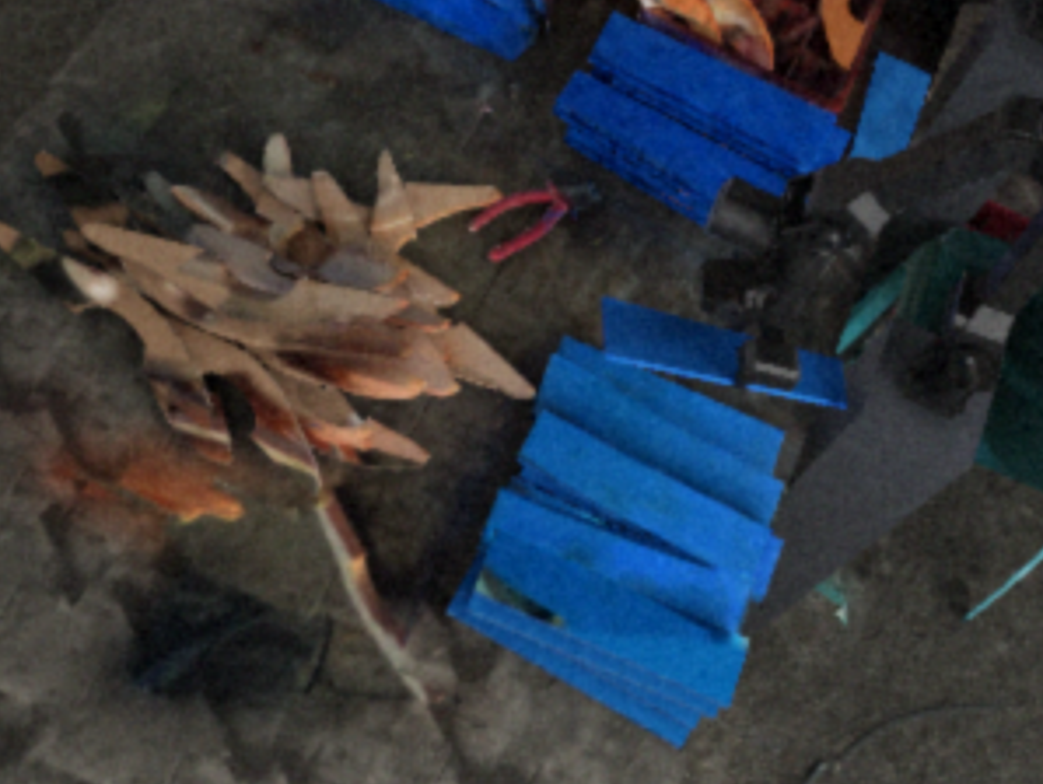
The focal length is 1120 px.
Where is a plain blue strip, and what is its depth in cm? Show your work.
Position in the image: (680, 589)
Endpoints: (490, 517), (748, 603)
Size in the image = √((748 − 490)² + (603 − 517)²) = 272 px
Real size ≈ 29.1 cm
Distance = focal length × real size ÷ size in the image = 1120 × 29.1 ÷ 272 = 119.8 cm
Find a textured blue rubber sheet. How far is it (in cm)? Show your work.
Position in the image: (799, 127)
Endpoints: (602, 35), (821, 144)
Size in the image = √((821 − 602)² + (144 − 35)²) = 245 px
Real size ≈ 28.6 cm
Distance = focal length × real size ÷ size in the image = 1120 × 28.6 ÷ 245 = 130.7 cm
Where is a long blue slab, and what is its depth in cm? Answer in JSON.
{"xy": [698, 358], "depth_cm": 124.6}
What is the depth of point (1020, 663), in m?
2.09
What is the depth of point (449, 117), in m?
1.38
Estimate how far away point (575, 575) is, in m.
1.16
